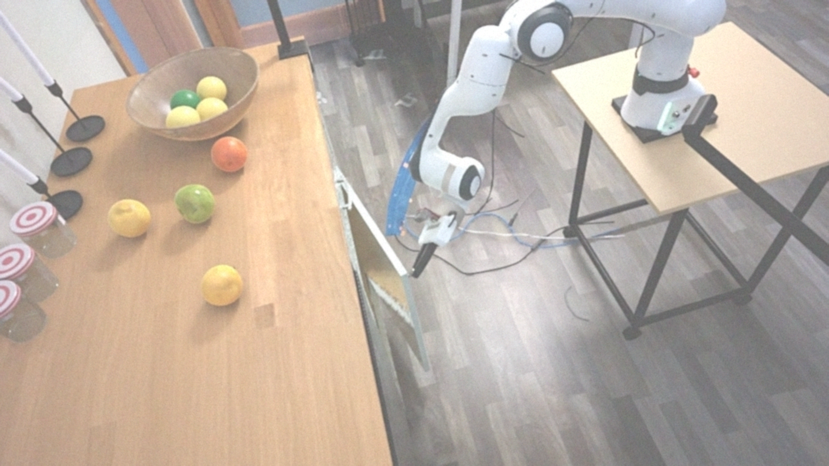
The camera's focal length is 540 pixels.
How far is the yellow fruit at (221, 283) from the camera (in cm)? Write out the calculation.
Real size ≈ 7.7 cm
Edge pixels: (221, 265), (221, 305)
Size in pixels = 305 − 265 = 40 px
Distance from the camera = focal length × real size / size in pixels = 540 × 7.7 / 40 = 104.0 cm
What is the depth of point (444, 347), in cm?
194.7
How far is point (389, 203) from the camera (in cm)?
242.7
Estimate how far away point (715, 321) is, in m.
1.888
